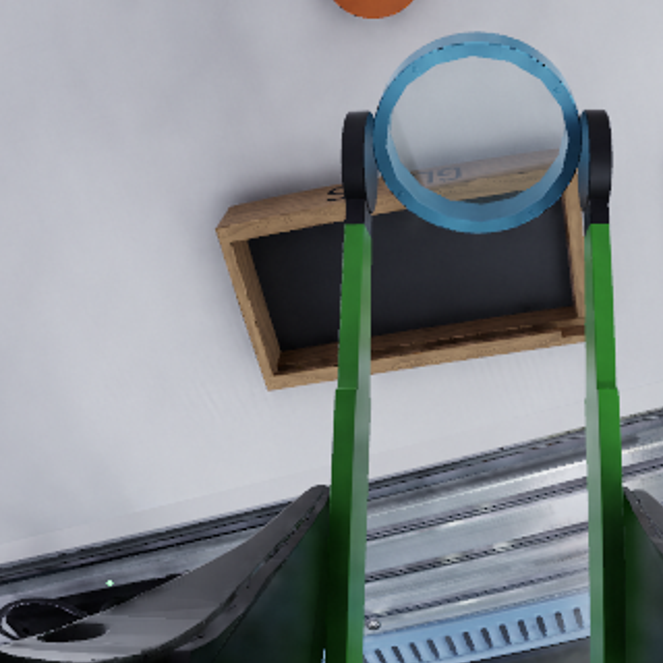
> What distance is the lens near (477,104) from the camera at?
about 0.147 m
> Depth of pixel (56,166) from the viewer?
about 0.337 m
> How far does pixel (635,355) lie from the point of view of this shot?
about 0.351 m
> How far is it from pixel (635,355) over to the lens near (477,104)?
about 0.237 m
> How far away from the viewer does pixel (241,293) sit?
about 0.328 m
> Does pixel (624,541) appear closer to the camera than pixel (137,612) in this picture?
no
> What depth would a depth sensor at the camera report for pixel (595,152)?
about 0.137 m
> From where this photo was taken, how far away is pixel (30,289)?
about 0.367 m
